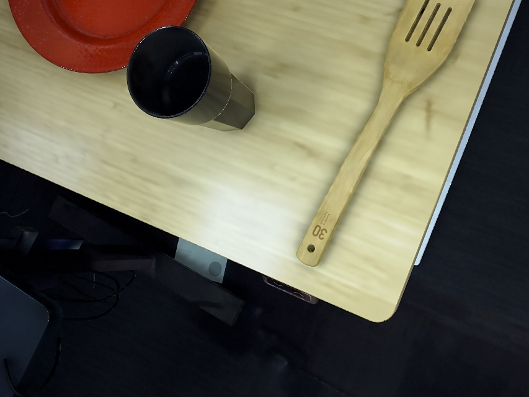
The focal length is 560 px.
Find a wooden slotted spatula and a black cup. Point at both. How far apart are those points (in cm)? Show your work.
Wooden slotted spatula: at (412, 71), depth ≈ 53.2 cm
Black cup: at (191, 84), depth ≈ 55.0 cm
Gap in the image plane ≈ 21.2 cm
Depth gap = 55.0 - 53.2 = 1.8 cm
Distance = √(gap in the image plane² + depth gap²) = √(21.2² + 1.8²) = 21.3 cm
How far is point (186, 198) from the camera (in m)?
0.595
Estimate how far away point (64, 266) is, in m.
1.088
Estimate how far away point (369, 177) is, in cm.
54.6
